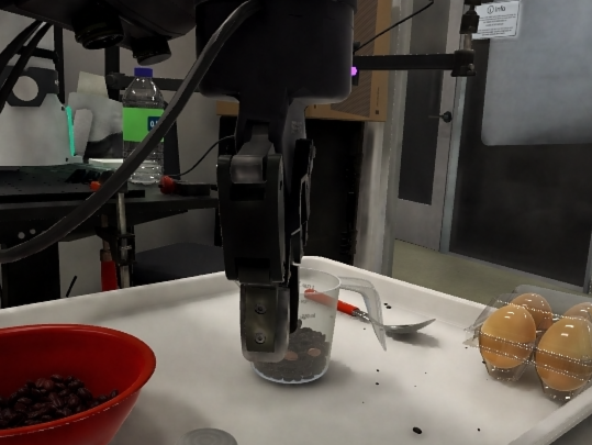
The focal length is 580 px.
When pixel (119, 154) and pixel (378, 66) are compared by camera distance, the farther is pixel (119, 154).
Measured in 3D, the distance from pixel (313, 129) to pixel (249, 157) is 194 centimeters.
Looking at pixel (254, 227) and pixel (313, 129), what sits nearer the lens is pixel (254, 227).
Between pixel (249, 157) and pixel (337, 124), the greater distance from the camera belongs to pixel (337, 124).
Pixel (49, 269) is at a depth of 84 centimeters.
